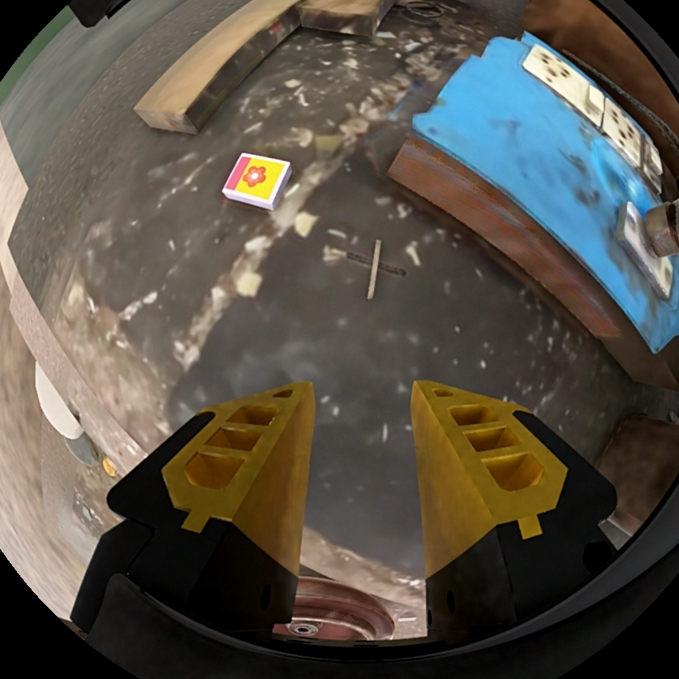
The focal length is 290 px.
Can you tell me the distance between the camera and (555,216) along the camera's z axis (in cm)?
9.4

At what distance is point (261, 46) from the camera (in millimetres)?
136

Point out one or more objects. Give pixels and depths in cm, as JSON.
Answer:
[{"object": "blue-topped rectangular block", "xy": [562, 210], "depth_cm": 9.4}, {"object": "wooden plank", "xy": [165, 107], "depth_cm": 12.6}, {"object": "yellow pink matchbox", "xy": [247, 184], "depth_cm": 14.2}]

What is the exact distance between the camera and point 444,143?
3.72 inches

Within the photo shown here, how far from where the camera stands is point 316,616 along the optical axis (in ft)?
0.547

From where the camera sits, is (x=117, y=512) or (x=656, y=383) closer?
(x=117, y=512)

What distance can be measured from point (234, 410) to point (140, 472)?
1.25 inches

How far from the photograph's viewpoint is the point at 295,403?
0.076 metres

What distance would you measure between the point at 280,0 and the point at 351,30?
77mm

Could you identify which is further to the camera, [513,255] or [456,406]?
[513,255]

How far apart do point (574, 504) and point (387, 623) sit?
294mm

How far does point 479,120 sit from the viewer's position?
9.5 centimetres

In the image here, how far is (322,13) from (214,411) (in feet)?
0.954

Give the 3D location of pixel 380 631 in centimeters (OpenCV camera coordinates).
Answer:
(3.7, 29.5, 18.2)

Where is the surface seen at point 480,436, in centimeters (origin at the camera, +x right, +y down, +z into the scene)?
(3.2, 2.3, 5.8)

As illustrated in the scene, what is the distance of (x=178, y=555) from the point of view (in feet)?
0.089

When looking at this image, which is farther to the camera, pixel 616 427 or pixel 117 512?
pixel 616 427

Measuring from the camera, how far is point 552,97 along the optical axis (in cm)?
9.5
